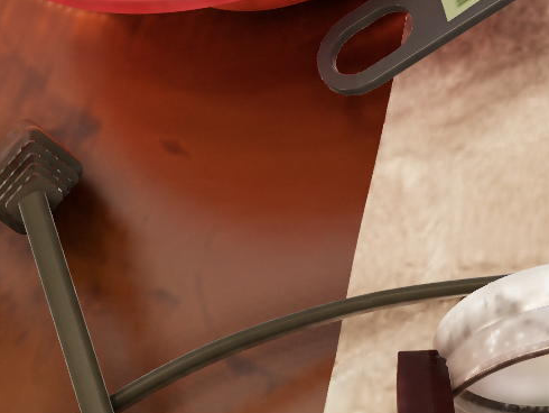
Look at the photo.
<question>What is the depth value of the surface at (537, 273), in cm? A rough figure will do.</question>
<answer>15</answer>
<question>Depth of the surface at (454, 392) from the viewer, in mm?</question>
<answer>149</answer>
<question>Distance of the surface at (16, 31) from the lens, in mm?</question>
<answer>308</answer>
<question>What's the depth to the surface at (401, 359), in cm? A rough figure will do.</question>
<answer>16</answer>
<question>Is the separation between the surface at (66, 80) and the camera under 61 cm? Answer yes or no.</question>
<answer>Yes.</answer>
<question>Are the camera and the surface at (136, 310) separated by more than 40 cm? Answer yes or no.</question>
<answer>No.</answer>
